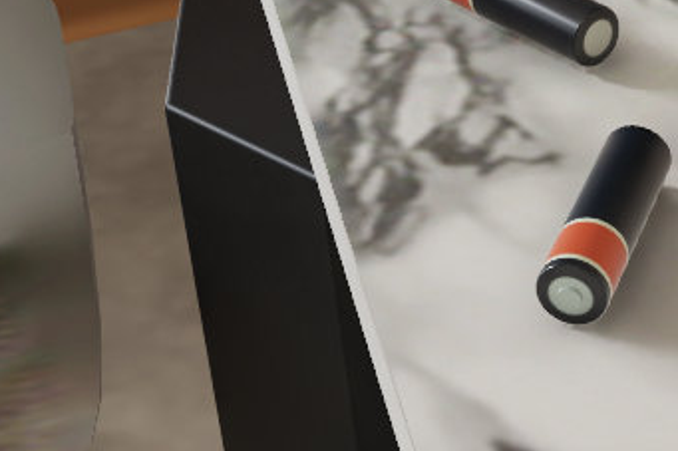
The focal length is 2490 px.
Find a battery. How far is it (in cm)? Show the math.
Position in the image: (637, 153)
Edge pixels: (572, 208), (638, 241)
Apparent size = √((638 - 572)² + (241 - 208)²) = 74 px
Real size ≈ 1.4 cm
Distance = focal length × real size / apparent size = 2490 × 1.4 / 74 = 47.1 cm
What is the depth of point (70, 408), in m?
1.145
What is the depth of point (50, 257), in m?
1.100
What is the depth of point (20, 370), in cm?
113.0
